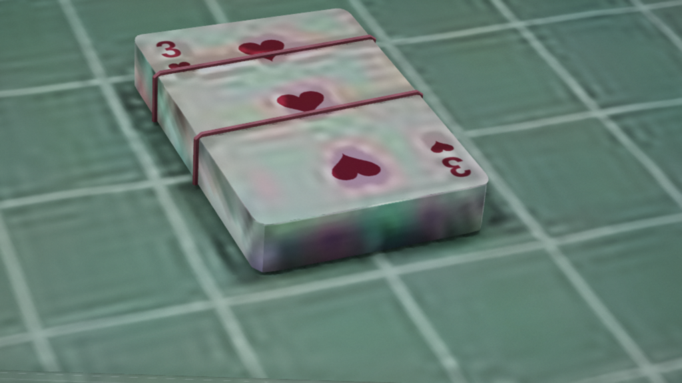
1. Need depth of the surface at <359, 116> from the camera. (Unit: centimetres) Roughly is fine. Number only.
42
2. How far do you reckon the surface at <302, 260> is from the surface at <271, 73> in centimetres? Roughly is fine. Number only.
6
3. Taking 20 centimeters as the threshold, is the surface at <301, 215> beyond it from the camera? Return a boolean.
true
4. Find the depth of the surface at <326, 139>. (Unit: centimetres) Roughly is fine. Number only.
41
